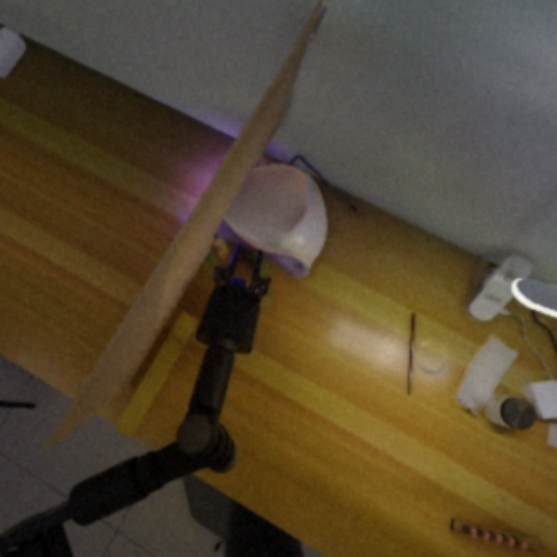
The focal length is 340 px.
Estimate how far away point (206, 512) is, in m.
1.259
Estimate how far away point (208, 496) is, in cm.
126.8
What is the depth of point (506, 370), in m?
0.619
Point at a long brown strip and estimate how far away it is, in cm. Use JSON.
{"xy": [177, 243], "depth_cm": 33.6}
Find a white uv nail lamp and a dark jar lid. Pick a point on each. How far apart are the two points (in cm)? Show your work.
White uv nail lamp: pixel (275, 217), depth ≈ 58.4 cm
Dark jar lid: pixel (516, 406), depth ≈ 56.6 cm
Offset across the image ≈ 51.1 cm
Depth offset = 58.4 − 56.6 = 1.8 cm
Straight-line distance = √(offset across the image² + depth offset²) = √(51.1² + 1.8²) = 51.1 cm
